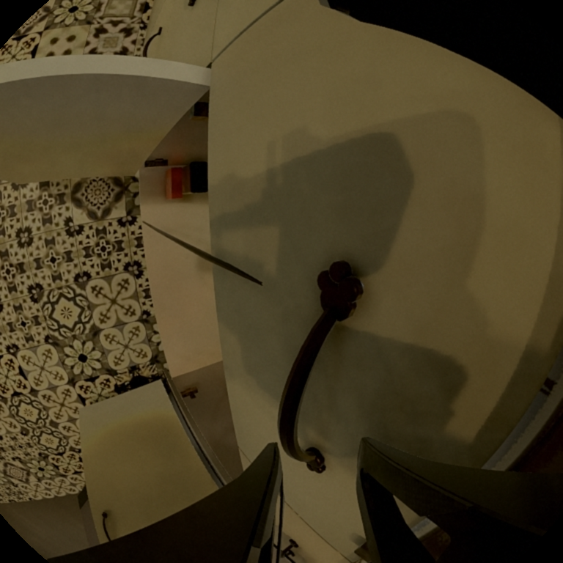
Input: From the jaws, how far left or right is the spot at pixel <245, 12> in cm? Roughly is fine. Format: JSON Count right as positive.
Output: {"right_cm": -4}
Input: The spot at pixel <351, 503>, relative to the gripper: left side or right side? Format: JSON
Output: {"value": "right"}
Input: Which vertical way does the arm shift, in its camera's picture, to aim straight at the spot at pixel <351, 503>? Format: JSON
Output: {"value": "down"}
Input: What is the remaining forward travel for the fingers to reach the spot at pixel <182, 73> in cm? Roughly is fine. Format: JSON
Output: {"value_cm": 6}
